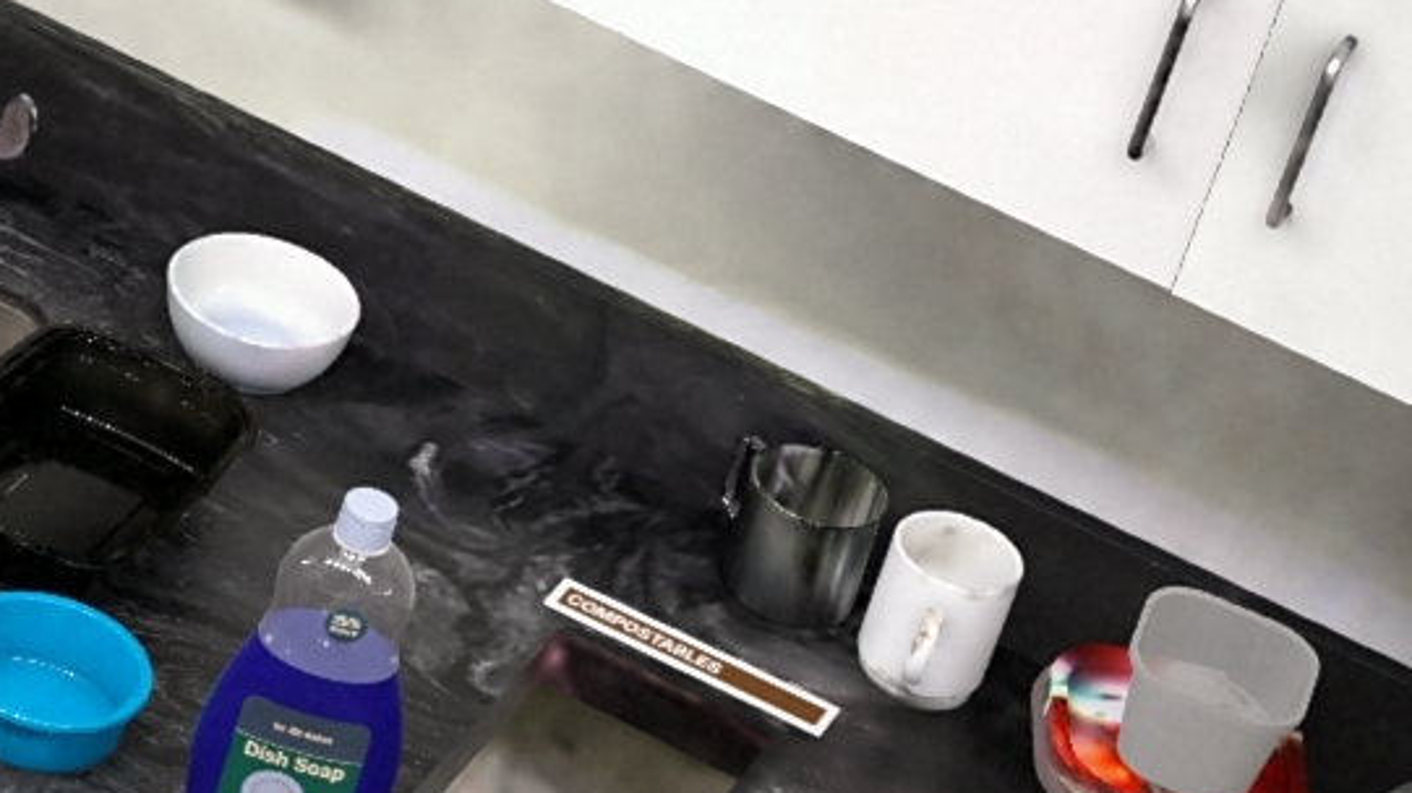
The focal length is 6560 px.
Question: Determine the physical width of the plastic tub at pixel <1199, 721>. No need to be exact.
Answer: 0.1 metres

